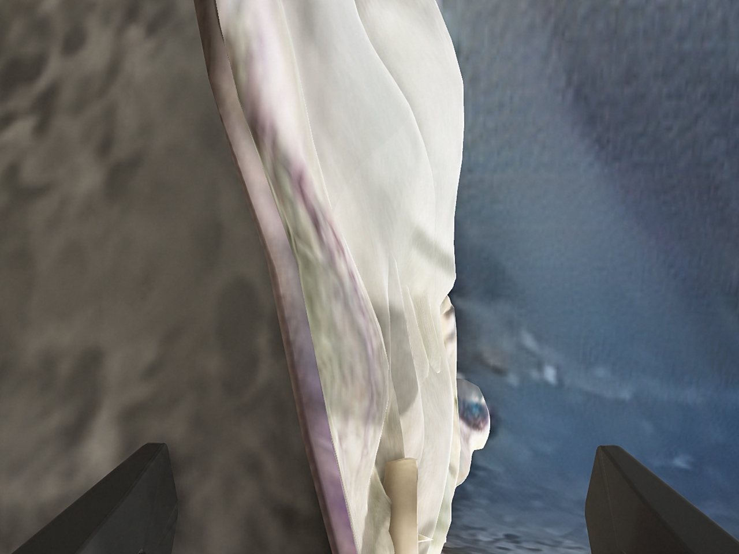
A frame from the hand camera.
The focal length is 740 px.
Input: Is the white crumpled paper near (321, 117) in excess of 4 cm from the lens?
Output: Yes
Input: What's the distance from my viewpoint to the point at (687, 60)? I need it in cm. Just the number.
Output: 16.9
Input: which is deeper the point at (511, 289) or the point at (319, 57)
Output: point at (511, 289)
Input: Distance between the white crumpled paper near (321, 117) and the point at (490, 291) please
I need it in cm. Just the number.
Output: 12.1
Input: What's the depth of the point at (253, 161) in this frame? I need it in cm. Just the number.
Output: 6.8
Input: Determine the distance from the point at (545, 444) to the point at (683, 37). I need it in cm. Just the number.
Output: 12.0
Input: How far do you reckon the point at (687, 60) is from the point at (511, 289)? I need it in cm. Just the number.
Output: 6.9
